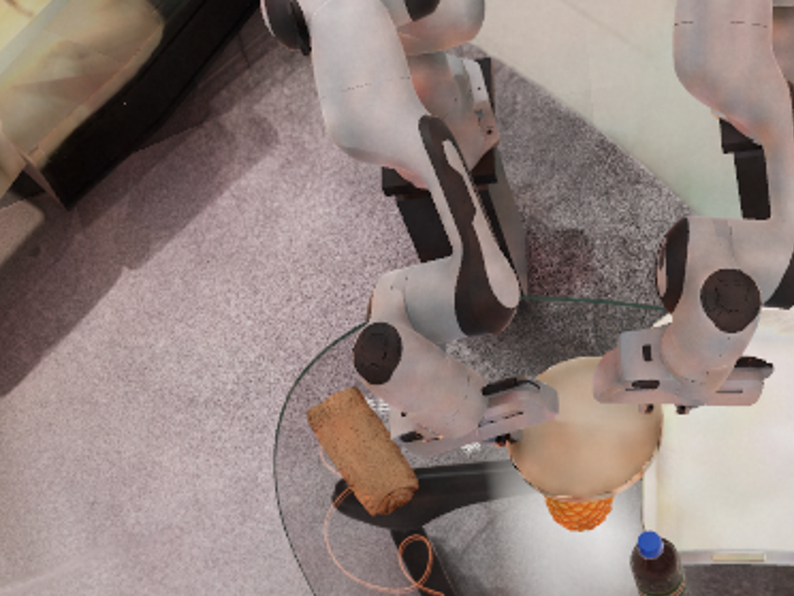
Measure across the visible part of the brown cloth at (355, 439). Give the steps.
Actual size ≈ 19.0 cm
Edge pixels: (329, 397), (398, 508)
Size in the image = √((398 − 329)² + (508 − 397)²) = 131 px
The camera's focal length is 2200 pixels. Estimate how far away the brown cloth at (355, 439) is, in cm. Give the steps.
Depth = focal length × actual size / size in the image = 2200 × 19.0 / 131 = 319.1 cm
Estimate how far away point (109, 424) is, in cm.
366.0
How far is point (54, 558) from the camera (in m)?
3.586
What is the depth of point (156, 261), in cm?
376.1
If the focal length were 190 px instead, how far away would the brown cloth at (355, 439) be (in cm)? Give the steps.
Depth = focal length × actual size / size in the image = 190 × 19.0 / 131 = 27.6 cm
